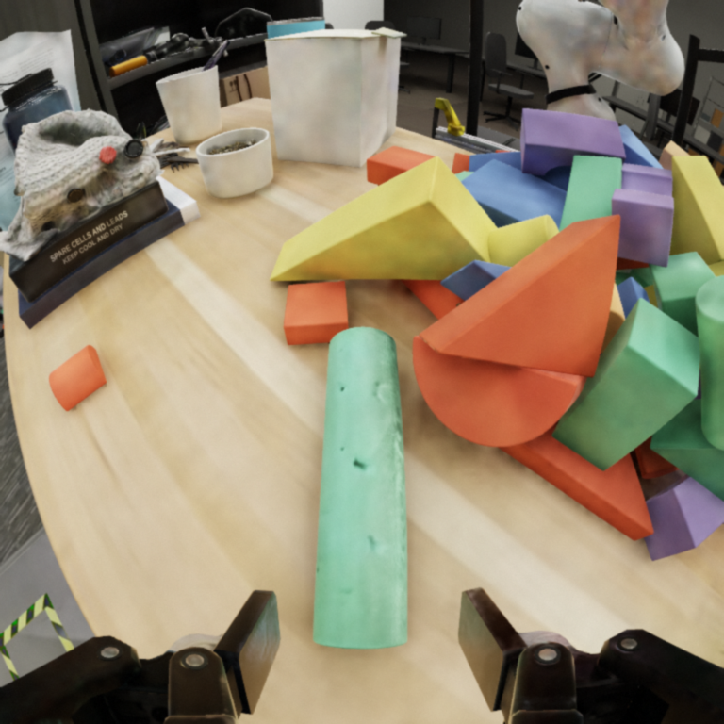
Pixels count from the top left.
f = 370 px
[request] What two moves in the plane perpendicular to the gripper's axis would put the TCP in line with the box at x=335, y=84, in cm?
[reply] 3.0 centimeters to the left / 39.3 centimeters up
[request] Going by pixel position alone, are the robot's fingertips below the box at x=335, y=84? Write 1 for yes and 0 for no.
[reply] 1
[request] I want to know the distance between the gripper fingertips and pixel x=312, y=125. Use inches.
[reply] Around 17.0 inches
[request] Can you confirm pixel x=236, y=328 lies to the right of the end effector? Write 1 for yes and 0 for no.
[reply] 0
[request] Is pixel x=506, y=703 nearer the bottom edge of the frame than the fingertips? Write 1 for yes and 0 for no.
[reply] 1
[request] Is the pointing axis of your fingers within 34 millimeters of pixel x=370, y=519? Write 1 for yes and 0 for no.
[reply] 1
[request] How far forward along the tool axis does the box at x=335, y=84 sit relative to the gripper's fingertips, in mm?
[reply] Around 153 millimeters
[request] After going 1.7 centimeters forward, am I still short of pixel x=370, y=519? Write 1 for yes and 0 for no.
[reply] 1
